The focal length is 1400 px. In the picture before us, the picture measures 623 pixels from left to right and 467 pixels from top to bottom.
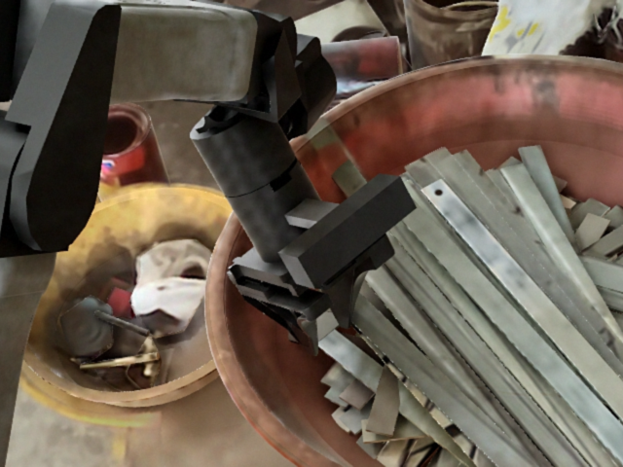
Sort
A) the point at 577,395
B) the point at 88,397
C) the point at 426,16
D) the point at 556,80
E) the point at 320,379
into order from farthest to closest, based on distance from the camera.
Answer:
the point at 426,16 > the point at 88,397 > the point at 556,80 > the point at 320,379 > the point at 577,395

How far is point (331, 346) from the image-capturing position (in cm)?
107.3

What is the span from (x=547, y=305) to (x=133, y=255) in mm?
1134

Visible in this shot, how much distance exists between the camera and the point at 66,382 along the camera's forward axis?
183.8 centimetres

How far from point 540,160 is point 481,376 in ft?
0.757

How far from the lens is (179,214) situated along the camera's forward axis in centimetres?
205.1

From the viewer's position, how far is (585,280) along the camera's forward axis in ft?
3.482

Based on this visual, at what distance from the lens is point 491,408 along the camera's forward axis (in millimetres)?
998

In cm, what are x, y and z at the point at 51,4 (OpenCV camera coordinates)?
(-12.7, -11.2, 67.9)

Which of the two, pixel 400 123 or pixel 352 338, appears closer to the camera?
pixel 352 338

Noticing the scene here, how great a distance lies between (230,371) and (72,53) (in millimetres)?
372

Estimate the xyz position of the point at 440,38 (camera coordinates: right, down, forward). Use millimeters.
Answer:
(193, -292, 2091)

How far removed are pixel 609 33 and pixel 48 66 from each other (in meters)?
1.245

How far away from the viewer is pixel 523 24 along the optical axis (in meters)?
1.854

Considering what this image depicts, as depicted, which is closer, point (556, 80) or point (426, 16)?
point (556, 80)

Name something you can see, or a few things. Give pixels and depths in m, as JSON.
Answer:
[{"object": "metal strip", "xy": [348, 358], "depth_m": 1.064}]

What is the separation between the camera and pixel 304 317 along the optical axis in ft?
3.096

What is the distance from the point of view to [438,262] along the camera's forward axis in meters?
1.063
